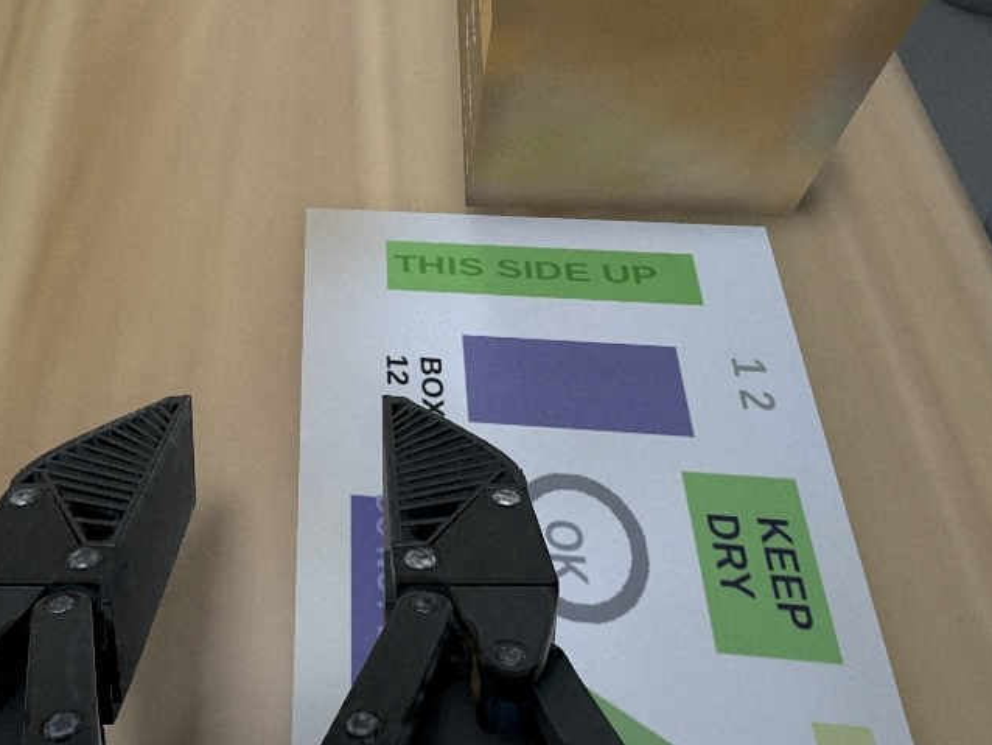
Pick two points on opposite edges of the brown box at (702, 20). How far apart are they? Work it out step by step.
True span ≈ 12.6 cm
Edge pixels: (457, 16), (910, 25)
Span in pixels = √((910 − 457)² + (25 − 16)²) = 453 px
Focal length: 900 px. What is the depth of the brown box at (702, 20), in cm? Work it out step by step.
Depth = focal length × true span ÷ span in pixels = 900 × 12.6 ÷ 453 = 25.0 cm
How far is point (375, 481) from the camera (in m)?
0.239
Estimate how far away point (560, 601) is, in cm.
22.2
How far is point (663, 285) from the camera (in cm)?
27.2
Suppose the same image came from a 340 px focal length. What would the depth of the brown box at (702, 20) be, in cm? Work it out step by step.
Depth = focal length × true span ÷ span in pixels = 340 × 12.6 ÷ 453 = 9.5 cm
